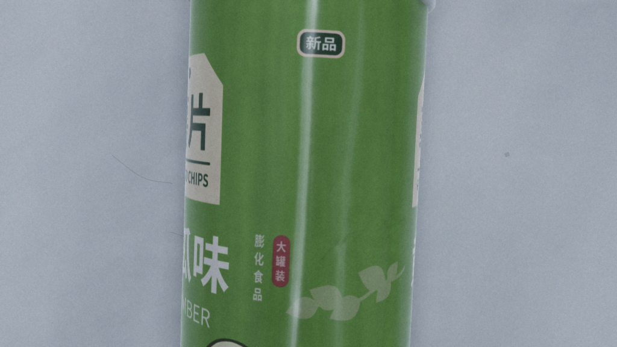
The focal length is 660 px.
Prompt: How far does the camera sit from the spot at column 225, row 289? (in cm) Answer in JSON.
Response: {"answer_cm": 16.0}

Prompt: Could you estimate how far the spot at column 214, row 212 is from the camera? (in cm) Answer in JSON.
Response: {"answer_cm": 16.2}

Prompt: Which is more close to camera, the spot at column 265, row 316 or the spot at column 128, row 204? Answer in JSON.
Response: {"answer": "spot at column 265, row 316"}

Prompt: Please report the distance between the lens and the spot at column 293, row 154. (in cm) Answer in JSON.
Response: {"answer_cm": 15.3}

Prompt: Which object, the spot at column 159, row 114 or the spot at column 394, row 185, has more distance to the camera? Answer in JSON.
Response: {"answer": "spot at column 159, row 114"}

